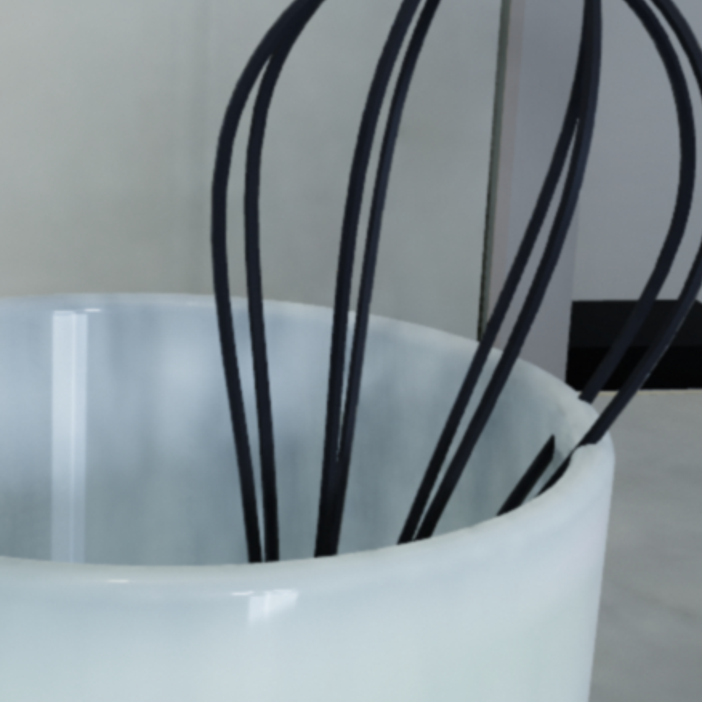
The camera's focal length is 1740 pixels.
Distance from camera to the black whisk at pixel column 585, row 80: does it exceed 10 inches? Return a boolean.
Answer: false
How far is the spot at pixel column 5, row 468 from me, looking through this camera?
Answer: 11.1 inches
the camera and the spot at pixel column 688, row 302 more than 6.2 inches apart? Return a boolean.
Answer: true
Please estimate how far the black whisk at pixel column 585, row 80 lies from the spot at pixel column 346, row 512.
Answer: 4.4 inches
